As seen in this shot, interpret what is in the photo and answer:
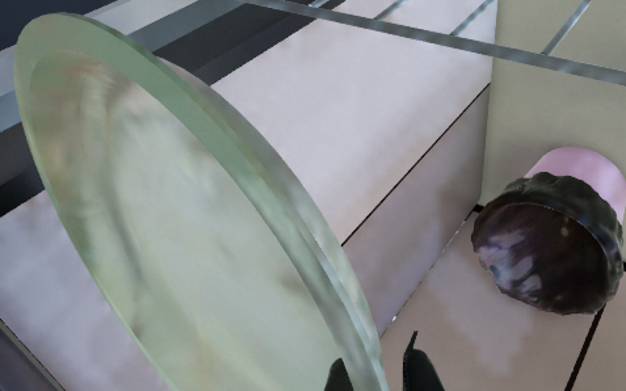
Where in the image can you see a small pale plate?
(205, 218)

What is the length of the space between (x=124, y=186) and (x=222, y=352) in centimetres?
5.7

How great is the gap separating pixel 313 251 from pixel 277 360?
73 millimetres

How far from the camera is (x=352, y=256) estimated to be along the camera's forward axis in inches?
28.16

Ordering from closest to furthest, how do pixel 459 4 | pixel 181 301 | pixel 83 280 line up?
pixel 181 301 → pixel 83 280 → pixel 459 4

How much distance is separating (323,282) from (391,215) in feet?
2.31

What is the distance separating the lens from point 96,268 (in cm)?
17.5

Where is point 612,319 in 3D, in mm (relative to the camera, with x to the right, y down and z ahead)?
(512, 212, 861)

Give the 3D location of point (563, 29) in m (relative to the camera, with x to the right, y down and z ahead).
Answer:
(0.095, -0.063, 0.183)

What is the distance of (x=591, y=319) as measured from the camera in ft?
2.85

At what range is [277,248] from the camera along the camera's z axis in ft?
0.35

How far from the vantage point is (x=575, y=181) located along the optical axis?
2.538 ft

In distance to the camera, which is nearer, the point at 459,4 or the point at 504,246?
the point at 459,4

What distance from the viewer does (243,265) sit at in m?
0.12

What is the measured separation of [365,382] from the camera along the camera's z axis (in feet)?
0.26

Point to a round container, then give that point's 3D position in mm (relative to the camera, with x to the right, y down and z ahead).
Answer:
(549, 225), at (449, 56, 951)

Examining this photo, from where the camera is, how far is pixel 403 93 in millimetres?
663

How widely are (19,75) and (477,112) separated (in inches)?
34.03

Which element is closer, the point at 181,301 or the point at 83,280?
the point at 181,301
